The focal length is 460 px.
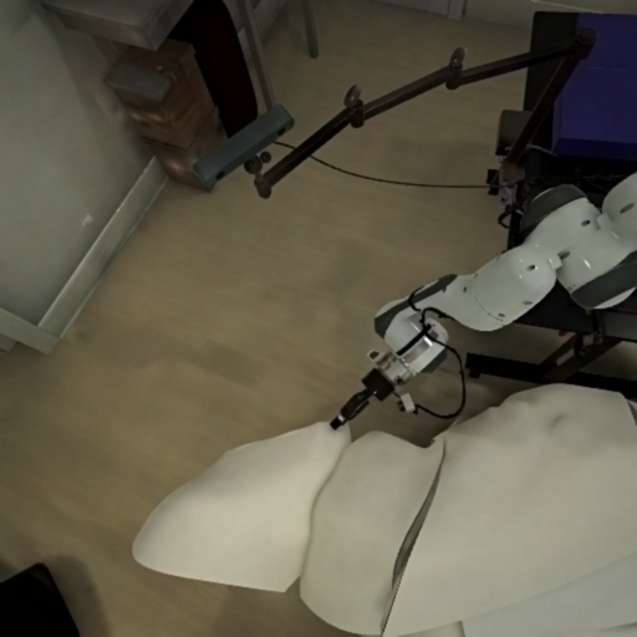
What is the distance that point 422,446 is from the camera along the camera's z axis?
173.9 centimetres

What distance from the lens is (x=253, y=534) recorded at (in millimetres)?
995

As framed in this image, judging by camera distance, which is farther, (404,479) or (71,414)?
(71,414)

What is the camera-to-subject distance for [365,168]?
223.5 centimetres

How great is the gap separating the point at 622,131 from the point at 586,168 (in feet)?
0.362

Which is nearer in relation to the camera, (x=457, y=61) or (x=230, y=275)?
(x=457, y=61)

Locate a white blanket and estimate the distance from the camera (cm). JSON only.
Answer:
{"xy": [564, 539], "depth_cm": 85.4}

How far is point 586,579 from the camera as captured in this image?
92.4 centimetres

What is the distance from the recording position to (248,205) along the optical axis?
223.5cm

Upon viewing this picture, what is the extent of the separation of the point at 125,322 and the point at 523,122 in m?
1.733

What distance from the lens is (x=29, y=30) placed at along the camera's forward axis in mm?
1501

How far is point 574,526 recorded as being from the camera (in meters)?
0.859

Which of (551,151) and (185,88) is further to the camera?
(185,88)

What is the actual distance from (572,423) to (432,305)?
1.214 feet

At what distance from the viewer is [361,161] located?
225.4 cm

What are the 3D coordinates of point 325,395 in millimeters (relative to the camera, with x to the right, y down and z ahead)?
(27, 306, 1853)

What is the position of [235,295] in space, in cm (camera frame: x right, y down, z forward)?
(-36.8, -10.2, 206.4)

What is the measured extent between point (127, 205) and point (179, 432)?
1084 mm
